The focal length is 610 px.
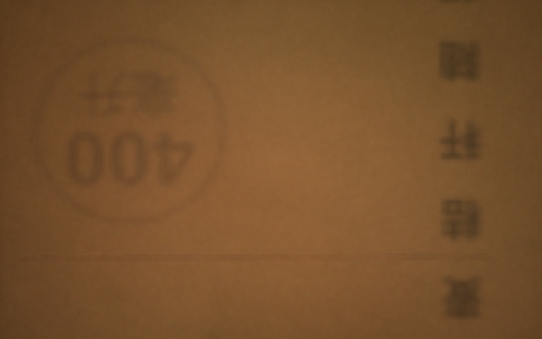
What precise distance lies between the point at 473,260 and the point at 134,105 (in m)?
0.039

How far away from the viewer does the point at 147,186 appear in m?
0.065

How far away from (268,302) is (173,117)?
0.022 metres

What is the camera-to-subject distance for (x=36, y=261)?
6.6 centimetres

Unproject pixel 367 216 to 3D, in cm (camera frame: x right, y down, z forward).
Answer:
(1.0, 0.5, 6.4)

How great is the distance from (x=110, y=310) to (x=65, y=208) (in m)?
0.012

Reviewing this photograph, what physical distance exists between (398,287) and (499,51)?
27 millimetres

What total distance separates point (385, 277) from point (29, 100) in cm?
4.3

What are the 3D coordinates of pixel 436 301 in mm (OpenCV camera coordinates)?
(17, 14, 64)

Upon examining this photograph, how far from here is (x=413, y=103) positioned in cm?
6.4

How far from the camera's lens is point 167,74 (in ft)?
0.214

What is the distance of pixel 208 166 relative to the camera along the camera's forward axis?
0.065 metres

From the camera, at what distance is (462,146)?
64 millimetres

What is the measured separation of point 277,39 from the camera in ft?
0.212

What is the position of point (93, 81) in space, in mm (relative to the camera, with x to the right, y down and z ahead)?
(-19, -9, 65)

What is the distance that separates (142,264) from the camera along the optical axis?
65 millimetres

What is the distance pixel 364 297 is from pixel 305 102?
0.071 ft

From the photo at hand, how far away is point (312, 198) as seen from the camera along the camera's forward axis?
65 mm
